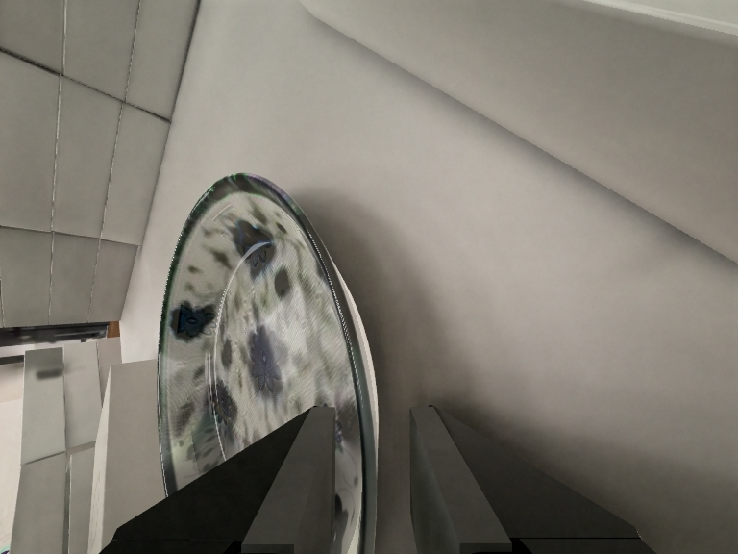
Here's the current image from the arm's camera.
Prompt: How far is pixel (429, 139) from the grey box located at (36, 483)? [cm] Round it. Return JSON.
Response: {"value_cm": 65}

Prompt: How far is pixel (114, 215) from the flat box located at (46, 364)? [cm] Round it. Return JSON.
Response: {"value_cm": 35}

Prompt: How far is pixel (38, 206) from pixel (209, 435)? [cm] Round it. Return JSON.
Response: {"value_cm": 37}

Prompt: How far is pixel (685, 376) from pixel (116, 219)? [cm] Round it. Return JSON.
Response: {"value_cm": 51}

